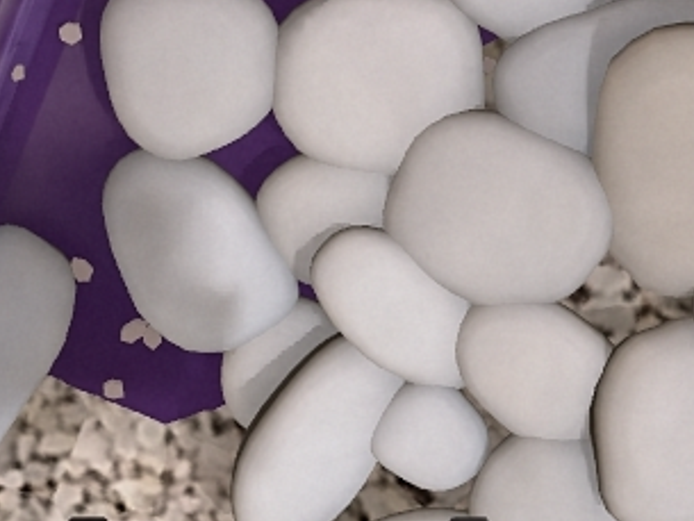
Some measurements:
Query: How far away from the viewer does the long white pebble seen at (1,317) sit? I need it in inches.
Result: 9.6 inches
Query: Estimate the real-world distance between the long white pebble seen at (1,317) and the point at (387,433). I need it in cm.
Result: 6.2 centimeters
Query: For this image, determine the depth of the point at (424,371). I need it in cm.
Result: 24.5 centimeters
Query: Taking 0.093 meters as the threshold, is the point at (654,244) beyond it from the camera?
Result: yep
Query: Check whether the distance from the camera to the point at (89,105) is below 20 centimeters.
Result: nope
